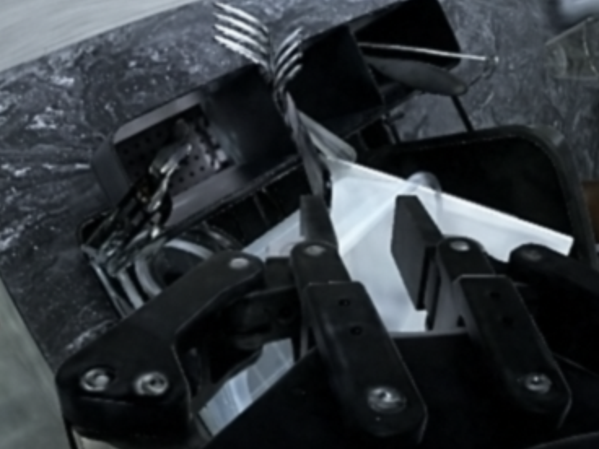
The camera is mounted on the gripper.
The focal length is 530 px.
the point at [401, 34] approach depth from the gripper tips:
26.3 centimeters.
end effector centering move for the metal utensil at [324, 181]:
0.8 centimeters left, then 0.1 centimeters up.
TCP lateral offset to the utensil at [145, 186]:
9.1 centimeters left.
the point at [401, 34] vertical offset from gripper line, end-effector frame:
4.2 centimeters up.
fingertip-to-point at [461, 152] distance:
25.4 centimeters.
